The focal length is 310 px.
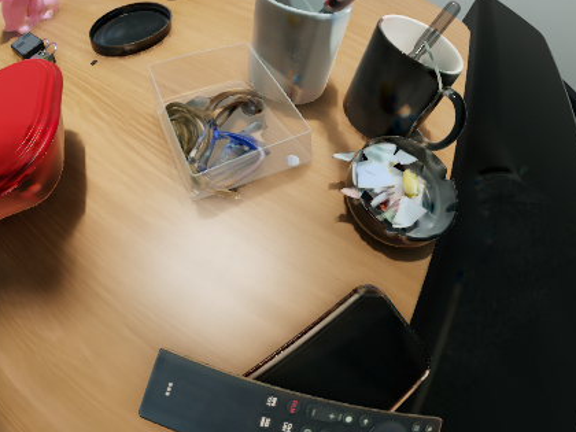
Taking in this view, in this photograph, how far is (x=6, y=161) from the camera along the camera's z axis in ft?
0.40

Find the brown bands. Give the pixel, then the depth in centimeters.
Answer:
(185,115), 22.4 centimeters

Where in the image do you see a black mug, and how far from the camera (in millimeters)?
[384, 103], 229 millimeters

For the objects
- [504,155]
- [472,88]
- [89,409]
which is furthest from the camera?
[472,88]

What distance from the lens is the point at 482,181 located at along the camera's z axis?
0.35 m

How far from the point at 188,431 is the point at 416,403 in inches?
7.94

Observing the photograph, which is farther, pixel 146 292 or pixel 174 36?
pixel 174 36

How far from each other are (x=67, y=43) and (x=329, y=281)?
15.37 inches

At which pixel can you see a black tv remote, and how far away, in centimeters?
[277, 428], 14.2 centimeters

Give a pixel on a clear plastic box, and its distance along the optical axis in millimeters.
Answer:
(184, 76), 238 millimeters

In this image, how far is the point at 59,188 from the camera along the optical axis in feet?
0.66

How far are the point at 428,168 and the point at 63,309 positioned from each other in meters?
0.30

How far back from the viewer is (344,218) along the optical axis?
23.2 cm

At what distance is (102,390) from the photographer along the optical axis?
153mm

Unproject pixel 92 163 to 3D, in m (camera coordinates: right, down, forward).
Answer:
(-0.157, -0.041, 0.215)

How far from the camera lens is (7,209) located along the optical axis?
0.15m

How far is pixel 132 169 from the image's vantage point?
0.22 metres

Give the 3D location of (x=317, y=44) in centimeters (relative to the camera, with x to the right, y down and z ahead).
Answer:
(2.1, -12.9, 21.1)

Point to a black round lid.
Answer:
[121,40]

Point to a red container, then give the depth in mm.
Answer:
(45, 178), 162 mm

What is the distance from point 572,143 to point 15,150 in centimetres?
82.7

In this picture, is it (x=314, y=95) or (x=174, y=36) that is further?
(x=174, y=36)

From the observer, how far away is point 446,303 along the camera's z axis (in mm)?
279
